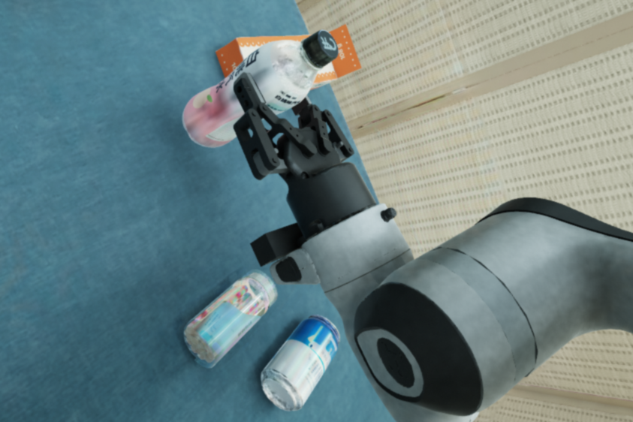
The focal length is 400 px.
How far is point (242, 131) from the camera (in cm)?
36.2
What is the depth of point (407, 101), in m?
1.23
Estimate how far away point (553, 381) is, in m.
1.23
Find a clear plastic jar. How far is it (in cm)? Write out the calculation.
Location: (249, 306)
Opposite edges: (209, 304), (242, 337)
Span in the image = sqrt((242 - 209)^2 + (337 - 304)^2) = 47 px
Physical span ≈ 5.3 cm
Distance from the camera = focal length * physical span / span in the image = 400 * 5.3 / 47 = 45.1 cm
